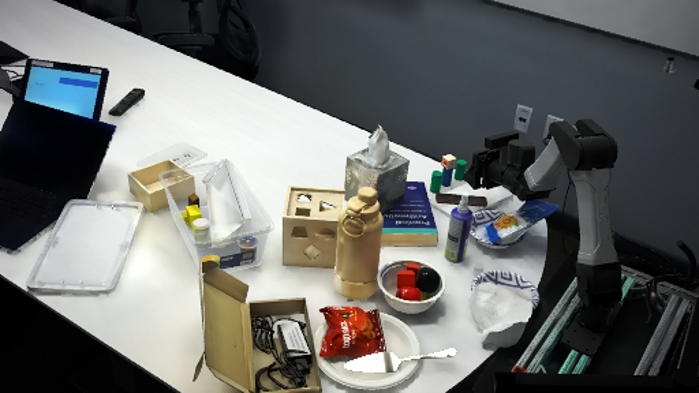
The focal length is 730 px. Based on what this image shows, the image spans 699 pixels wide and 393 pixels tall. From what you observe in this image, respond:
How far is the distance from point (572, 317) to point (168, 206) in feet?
3.410

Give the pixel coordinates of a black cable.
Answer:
(265, 329)

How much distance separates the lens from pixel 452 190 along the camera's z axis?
2.035 metres

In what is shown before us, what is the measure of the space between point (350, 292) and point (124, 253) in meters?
0.542

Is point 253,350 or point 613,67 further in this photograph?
point 613,67

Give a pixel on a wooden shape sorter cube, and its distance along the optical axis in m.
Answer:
(309, 239), 1.687 m

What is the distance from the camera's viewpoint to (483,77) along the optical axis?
10.605 feet

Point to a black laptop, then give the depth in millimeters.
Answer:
(33,149), 1968 millimeters

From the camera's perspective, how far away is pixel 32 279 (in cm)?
161.4

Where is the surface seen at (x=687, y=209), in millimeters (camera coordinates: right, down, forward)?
(1346, 52, 2910)

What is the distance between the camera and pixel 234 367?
4.468 ft

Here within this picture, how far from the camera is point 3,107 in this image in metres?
2.322

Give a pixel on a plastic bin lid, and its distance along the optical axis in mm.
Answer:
[66,255], 1698 mm

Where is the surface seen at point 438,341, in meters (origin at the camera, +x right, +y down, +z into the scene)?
(0.190, 0.308, 1.549)

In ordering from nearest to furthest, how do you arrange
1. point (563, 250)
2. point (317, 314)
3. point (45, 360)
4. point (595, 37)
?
point (317, 314)
point (45, 360)
point (595, 37)
point (563, 250)

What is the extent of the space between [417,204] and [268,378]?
675 millimetres

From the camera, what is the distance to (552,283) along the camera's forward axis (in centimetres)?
173.1

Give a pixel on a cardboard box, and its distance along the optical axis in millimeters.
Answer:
(221, 294), 1520 millimeters

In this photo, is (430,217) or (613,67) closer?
(430,217)

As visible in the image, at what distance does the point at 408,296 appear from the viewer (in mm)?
1585

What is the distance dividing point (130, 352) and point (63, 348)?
1.195 meters

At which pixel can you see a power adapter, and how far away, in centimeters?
[292, 332], 150.5 centimeters

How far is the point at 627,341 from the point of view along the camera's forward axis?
5.167 feet
